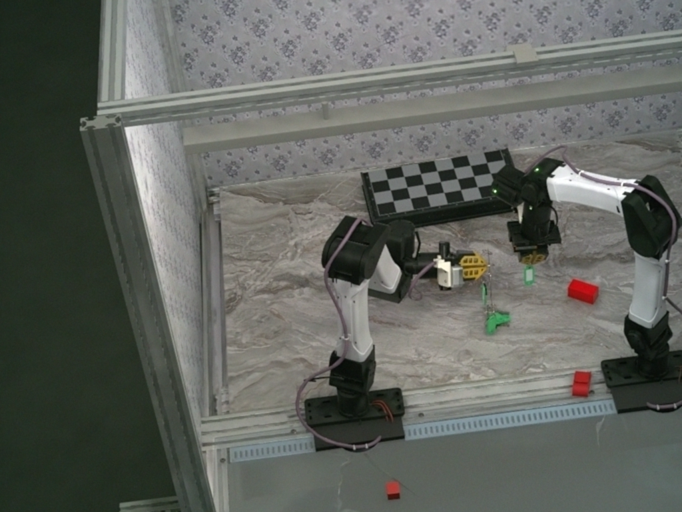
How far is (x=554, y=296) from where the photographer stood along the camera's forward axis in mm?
3263

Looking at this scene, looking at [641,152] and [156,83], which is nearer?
[156,83]

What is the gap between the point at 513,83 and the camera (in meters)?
3.532

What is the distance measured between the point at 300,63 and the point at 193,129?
3.941 feet

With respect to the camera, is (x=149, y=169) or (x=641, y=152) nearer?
(x=149, y=169)

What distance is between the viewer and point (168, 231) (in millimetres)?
2960

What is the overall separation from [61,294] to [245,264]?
4.221 ft

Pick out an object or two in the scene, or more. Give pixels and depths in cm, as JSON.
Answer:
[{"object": "red block", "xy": [581, 292], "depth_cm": 322.5}]

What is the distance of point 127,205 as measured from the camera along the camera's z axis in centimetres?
230.8

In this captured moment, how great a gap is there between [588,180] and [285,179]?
99.8cm

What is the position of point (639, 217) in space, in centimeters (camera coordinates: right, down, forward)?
(54.4, -7.0, 275.6)

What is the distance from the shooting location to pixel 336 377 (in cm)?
296.9

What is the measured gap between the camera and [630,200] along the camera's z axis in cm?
275.7

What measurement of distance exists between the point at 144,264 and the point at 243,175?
1.265 metres

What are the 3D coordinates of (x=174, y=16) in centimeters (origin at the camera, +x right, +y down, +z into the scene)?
(-36.6, -52.6, 332.1)

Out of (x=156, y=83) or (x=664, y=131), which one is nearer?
(x=156, y=83)

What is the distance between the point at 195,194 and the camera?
11.814ft

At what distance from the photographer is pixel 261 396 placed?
3.129 meters
